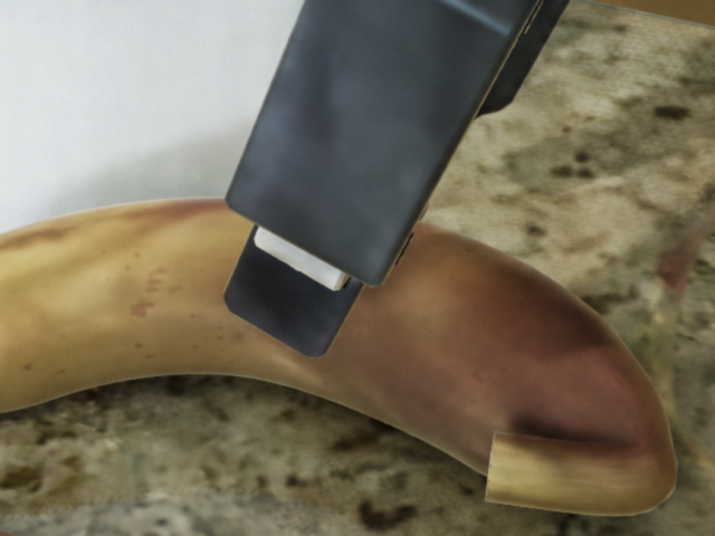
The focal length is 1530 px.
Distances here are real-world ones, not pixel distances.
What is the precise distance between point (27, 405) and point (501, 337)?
0.10m

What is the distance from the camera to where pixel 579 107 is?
1.347ft

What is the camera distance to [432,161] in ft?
0.69

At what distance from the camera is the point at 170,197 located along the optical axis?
355 millimetres

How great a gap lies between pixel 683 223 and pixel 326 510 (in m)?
0.12

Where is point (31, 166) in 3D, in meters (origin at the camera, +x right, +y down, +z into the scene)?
(-0.072, -0.022, 0.339)

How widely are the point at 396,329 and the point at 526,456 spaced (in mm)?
40

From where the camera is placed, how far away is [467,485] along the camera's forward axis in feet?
0.99

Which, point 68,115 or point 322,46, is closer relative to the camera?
point 322,46

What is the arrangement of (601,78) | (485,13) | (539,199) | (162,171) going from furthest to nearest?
(601,78) → (539,199) → (162,171) → (485,13)

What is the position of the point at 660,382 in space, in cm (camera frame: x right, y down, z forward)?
(6.4, 2.4, 32.5)

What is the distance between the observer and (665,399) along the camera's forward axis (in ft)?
1.05

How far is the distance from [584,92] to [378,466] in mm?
151

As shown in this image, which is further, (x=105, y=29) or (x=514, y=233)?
(x=514, y=233)

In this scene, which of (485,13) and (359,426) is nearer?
(485,13)

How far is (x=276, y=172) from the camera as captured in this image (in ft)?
0.73

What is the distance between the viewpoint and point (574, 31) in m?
0.44

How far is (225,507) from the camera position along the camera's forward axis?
11.79 inches

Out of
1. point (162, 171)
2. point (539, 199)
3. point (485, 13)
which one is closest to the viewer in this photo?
point (485, 13)

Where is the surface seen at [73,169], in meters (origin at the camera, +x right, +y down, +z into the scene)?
(-0.063, -0.022, 0.341)

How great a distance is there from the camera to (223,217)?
0.31 m

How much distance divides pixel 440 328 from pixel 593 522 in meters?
0.05

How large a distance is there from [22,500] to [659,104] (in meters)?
0.20
